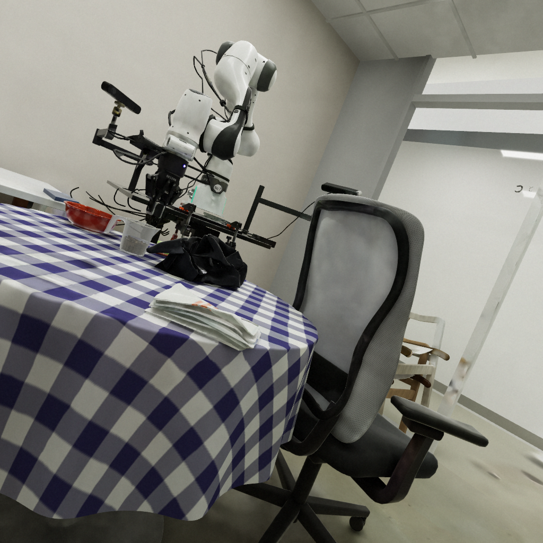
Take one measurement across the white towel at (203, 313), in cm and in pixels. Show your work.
Physical size ≈ 18.4 cm
Endpoints: (157, 294), (259, 338)
Apparent size = √((259 - 157)² + (338 - 294)²) = 111 px
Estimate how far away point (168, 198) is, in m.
1.025
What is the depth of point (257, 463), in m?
0.714
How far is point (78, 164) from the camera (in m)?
2.103
